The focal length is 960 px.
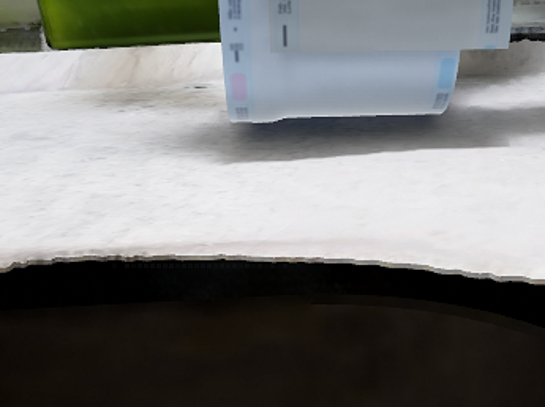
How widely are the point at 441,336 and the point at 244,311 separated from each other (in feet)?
0.200

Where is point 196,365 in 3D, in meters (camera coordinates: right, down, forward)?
(-0.023, 0.050, 0.302)

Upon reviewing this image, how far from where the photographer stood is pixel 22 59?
641 mm

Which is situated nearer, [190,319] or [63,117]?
[190,319]

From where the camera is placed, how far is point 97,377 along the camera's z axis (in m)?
0.305

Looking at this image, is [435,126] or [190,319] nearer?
[190,319]

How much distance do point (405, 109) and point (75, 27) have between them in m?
0.323

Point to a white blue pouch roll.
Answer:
(370, 19)

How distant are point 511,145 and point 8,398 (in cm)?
20.3

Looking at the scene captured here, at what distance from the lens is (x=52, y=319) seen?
0.993ft

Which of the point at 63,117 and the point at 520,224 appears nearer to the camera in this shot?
the point at 520,224

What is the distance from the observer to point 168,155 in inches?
15.58

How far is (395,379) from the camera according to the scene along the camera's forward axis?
291 millimetres

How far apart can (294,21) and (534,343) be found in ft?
0.541

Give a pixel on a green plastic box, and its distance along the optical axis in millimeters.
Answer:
(98, 3), 656 millimeters

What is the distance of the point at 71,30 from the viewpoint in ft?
2.170

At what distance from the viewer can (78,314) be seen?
0.992 feet

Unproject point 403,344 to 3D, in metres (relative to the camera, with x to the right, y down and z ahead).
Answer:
(0.039, 0.042, 0.287)

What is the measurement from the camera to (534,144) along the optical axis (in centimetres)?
37.1
